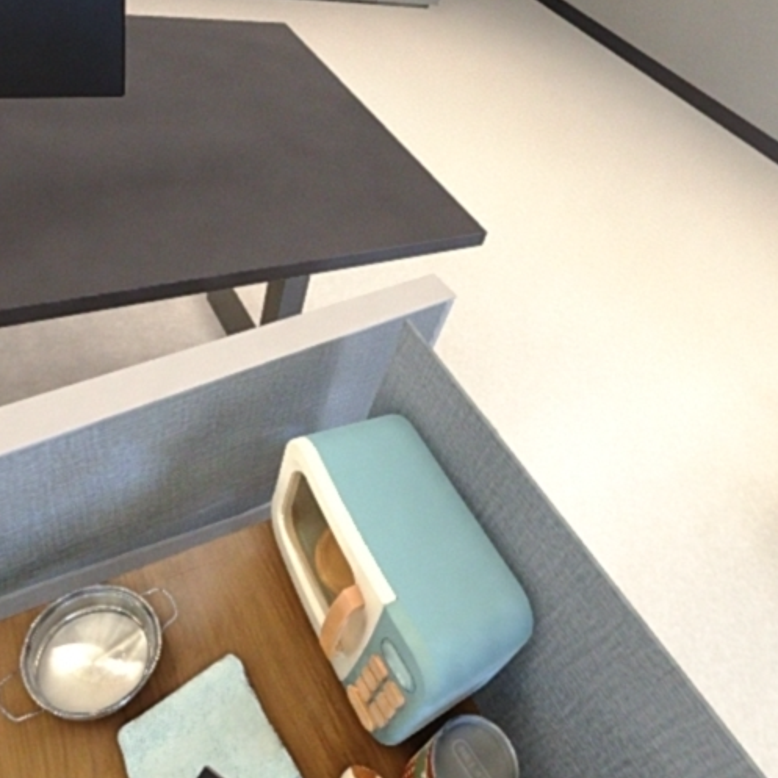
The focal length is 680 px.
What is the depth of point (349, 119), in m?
1.219
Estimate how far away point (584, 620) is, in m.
0.474
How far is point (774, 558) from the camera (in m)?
1.722
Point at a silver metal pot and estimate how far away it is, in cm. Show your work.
Pixel: (99, 677)
Endpoints: (33, 624), (143, 685)
Size in the image = √((143 - 33)² + (685 - 624)²) = 126 px
True size ≈ 9.8 cm
Distance = focal length · true size / size in the image = 680 · 9.8 / 126 = 52.9 cm
